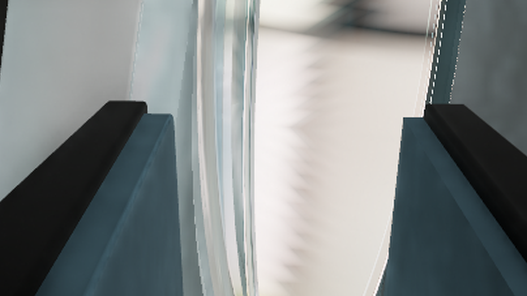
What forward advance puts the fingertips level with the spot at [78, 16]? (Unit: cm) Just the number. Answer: 2.3
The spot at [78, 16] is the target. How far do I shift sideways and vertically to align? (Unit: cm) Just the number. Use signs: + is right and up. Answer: [-2.7, 2.0]
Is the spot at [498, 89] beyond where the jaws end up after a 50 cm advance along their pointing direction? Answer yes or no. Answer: No.
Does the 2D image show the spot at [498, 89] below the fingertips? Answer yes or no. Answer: No.
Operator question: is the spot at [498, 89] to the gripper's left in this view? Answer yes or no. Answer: No.
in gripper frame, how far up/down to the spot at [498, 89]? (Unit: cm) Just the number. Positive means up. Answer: -4.8
